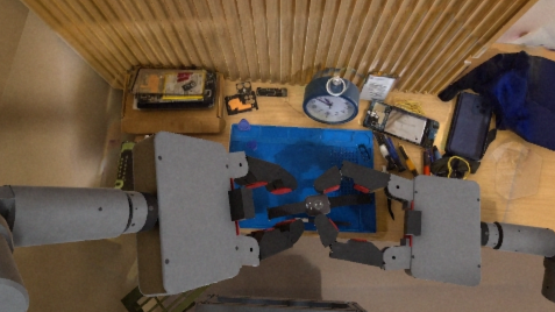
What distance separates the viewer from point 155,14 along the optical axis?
573mm

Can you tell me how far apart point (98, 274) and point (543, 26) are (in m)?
1.229

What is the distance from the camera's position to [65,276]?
0.725 meters

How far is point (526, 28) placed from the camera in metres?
0.720

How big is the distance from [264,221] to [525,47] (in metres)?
0.775

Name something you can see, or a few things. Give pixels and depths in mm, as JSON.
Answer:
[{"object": "brown cardboard box", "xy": [210, 122], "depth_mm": 706}, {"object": "clear plastic sheet", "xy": [518, 161], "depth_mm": 699}, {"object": "opened phone", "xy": [377, 113], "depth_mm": 725}, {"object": "blue alarm clock", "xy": [343, 98], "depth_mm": 622}, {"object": "dark phone case", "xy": [469, 127], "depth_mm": 718}]

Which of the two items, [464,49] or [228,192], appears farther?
[464,49]

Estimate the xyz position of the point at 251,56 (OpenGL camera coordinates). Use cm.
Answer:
(-4.8, 20.1, -65.8)

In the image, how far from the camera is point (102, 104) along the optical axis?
2.679 ft

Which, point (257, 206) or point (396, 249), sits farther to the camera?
point (257, 206)

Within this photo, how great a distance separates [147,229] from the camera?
34.7cm

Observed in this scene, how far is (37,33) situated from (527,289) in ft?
6.034

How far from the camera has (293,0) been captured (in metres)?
0.508

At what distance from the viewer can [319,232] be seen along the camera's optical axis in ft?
1.845

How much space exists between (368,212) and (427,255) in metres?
0.168

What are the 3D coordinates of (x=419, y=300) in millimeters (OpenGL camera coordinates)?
(599, -606, -1321)

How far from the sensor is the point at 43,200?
0.265 meters

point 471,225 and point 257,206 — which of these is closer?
point 471,225
